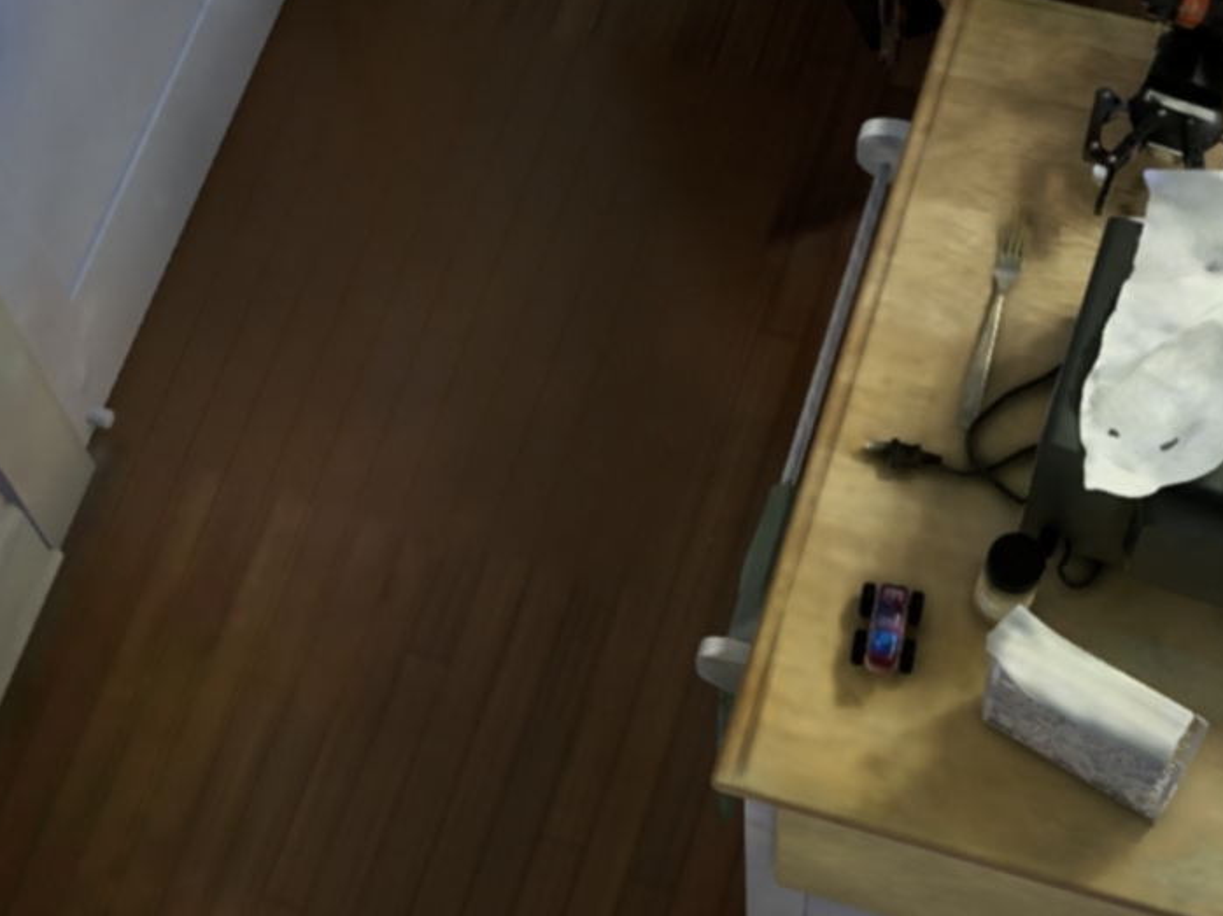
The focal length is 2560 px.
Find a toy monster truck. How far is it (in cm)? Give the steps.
Position in the image: (890, 606)
Endpoints: (880, 672), (894, 583)
Size in pixels = sqrt((894 - 880)^2 + (672 - 583)^2) = 90 px
Actual size: about 7.4 cm
Depth = focal length * actual size / size in pixels = 2560 * 7.4 / 90 = 210.5 cm
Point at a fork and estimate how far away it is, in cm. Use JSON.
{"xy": [976, 375], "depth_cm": 218.5}
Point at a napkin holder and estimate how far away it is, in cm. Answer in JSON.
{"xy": [1109, 755], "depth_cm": 194.9}
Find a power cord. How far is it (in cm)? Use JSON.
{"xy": [911, 458], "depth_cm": 214.2}
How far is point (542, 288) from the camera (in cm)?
327.2
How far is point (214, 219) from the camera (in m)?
3.351
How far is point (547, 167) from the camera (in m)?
3.347
